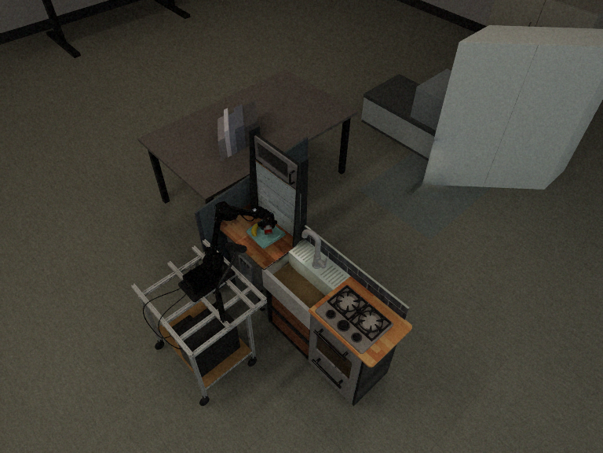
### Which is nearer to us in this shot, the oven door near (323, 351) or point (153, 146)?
The oven door near (323, 351)

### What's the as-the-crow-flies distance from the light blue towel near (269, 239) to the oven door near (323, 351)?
0.62 metres

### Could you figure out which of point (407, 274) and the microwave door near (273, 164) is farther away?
Point (407, 274)

